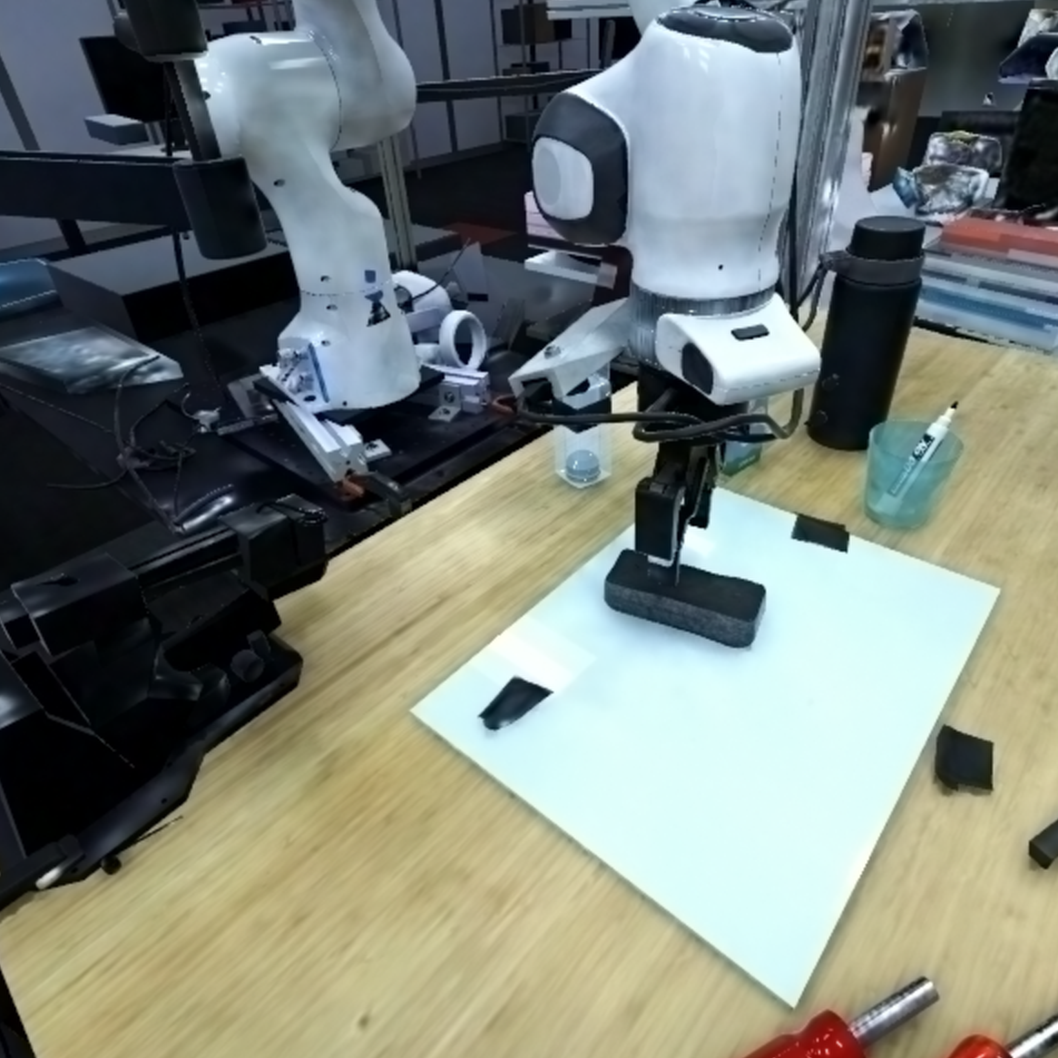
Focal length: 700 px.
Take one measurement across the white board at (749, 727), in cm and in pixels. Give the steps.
Physical span: about 29.7 cm
Opposite edges: (522, 615), (897, 800)
Apparent span = sqrt((897 - 522)^2 + (800 - 615)^2) = 418 px
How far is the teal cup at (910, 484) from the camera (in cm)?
67.4
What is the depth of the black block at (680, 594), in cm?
55.6
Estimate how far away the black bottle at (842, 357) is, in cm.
74.0
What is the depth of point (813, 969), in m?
0.37
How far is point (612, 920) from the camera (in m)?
0.39
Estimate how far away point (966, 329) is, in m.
1.13
